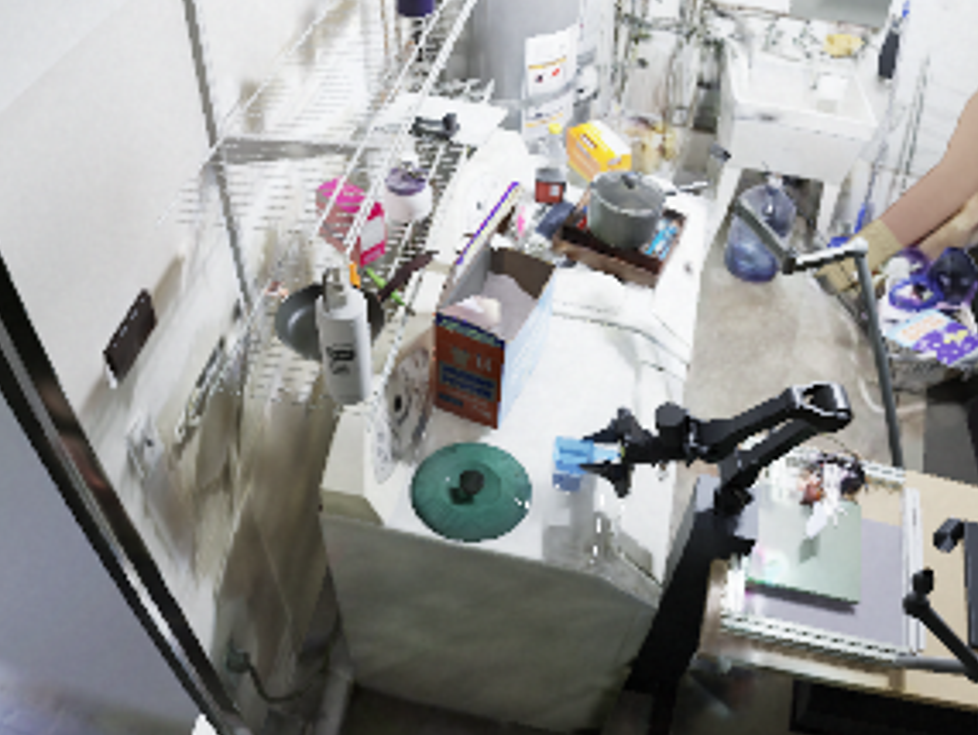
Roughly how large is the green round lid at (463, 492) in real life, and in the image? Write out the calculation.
Physical size ≈ 24.5 cm
Edges: (409, 492), (531, 492)
Size in pixels = 531 - 409 = 122 px
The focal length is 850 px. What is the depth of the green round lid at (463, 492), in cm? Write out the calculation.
Depth = focal length × physical size / size in pixels = 850 × 24.5 / 122 = 170.7 cm
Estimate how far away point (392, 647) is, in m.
2.090
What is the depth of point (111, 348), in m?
1.154
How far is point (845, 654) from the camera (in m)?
1.553
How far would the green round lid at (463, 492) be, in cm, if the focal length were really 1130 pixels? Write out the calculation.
Depth = focal length × physical size / size in pixels = 1130 × 24.5 / 122 = 226.9 cm
